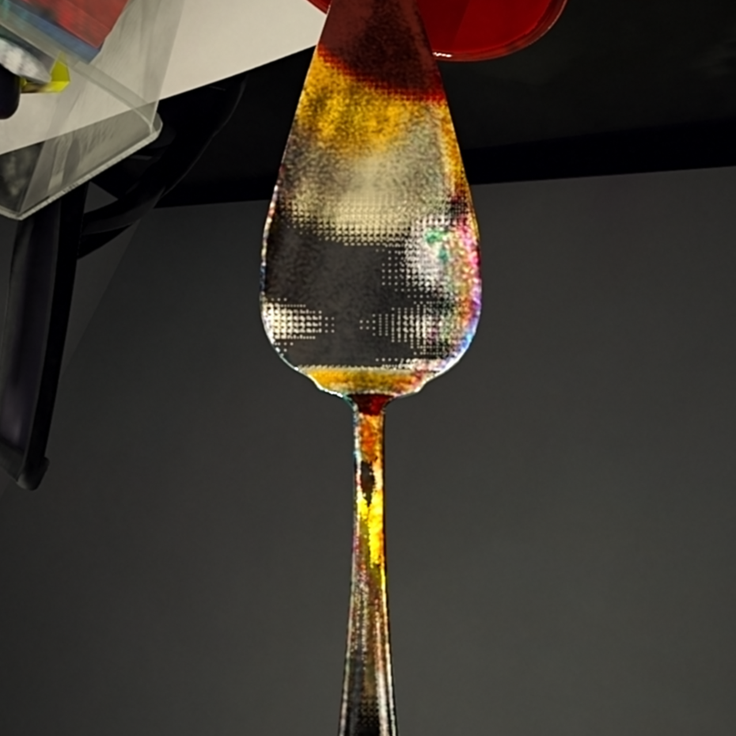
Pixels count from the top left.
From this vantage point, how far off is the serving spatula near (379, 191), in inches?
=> 7.5in
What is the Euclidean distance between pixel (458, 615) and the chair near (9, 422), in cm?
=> 81.9cm
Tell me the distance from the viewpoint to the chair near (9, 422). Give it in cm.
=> 130.7cm
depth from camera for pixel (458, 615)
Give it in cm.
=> 150.2cm
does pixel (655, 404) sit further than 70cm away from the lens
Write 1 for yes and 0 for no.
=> 1
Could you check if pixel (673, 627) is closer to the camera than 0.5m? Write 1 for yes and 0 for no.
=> 0
